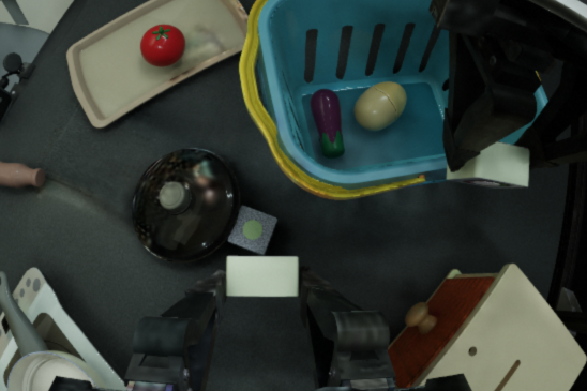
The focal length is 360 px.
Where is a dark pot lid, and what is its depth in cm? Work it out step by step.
Location: (177, 227)
Opposite edges: (185, 148), (185, 262)
Apparent span = 262 − 148 = 114 px
Real span ≈ 11.2 cm
Depth = focal length × real span ÷ apparent span = 360 × 11.2 ÷ 114 = 35.4 cm
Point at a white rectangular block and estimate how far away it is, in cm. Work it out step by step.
Location: (254, 284)
Opposite edges: (226, 276), (298, 276)
Apparent span = 298 − 226 = 72 px
Real span ≈ 3.7 cm
Depth = focal length × real span ÷ apparent span = 360 × 3.7 ÷ 72 = 18.5 cm
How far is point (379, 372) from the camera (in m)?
0.113
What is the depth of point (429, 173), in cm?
23.2
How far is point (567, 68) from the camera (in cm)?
12.8
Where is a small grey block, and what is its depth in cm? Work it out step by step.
Location: (245, 235)
Opposite edges: (245, 249), (260, 211)
Apparent span = √((260 − 245)² + (249 − 211)²) = 41 px
Real span ≈ 3.8 cm
Depth = focal length × real span ÷ apparent span = 360 × 3.8 ÷ 41 = 33.4 cm
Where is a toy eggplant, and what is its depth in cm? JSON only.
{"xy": [327, 114], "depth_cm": 34.0}
